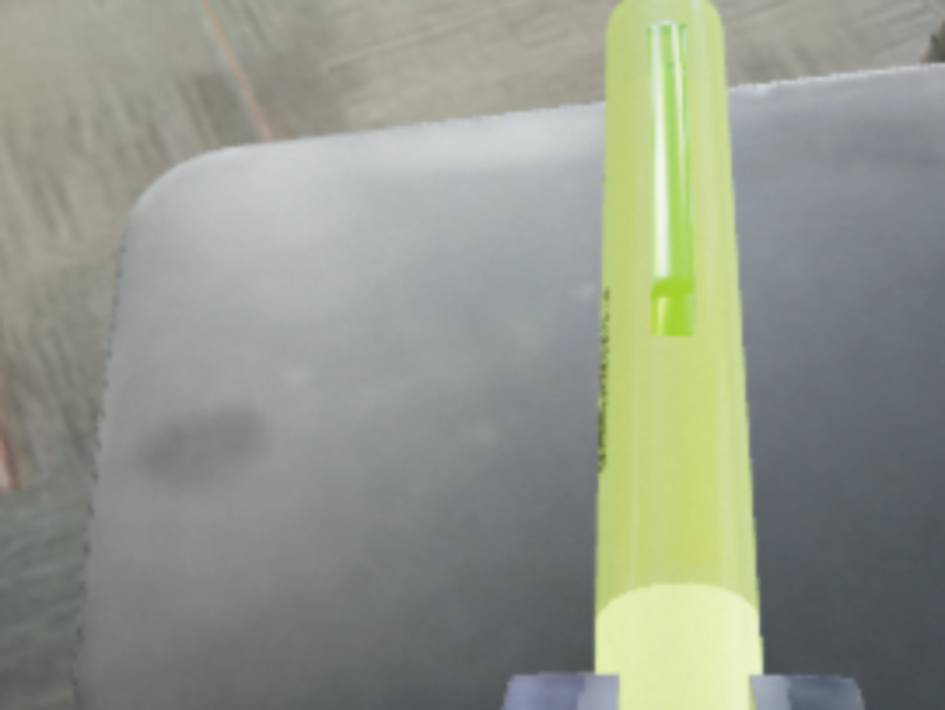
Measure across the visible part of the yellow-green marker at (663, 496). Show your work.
Physical size: about 1.2 cm
Opposite edges: (598, 497), (751, 496)
Apparent size = sqrt((751 - 598)^2 + (497 - 496)^2) = 153 px
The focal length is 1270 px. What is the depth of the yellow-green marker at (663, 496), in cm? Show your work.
Depth = focal length * physical size / apparent size = 1270 * 1.2 / 153 = 10.0 cm
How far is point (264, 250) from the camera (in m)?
0.271
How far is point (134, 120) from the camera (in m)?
1.259
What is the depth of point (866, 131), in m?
0.292
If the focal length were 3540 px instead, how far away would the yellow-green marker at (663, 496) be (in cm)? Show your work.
Depth = focal length * physical size / apparent size = 3540 * 1.2 / 153 = 27.8 cm
